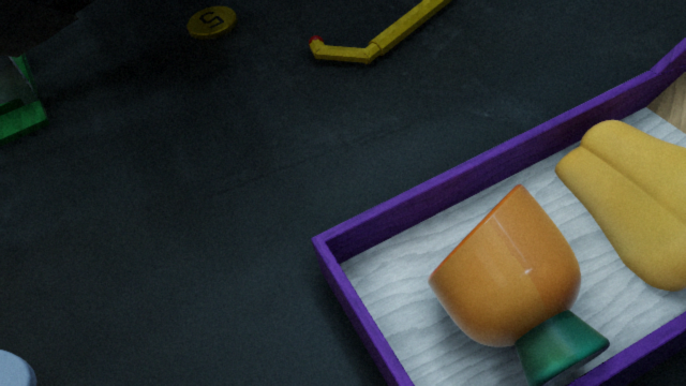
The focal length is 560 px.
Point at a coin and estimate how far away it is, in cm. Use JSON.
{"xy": [213, 16], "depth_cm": 28.0}
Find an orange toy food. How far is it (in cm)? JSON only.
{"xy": [519, 262], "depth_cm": 12.7}
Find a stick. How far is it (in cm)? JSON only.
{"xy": [325, 54], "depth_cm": 24.3}
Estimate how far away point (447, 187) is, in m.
0.17
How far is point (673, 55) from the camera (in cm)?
18.7
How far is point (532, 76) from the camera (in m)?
0.22
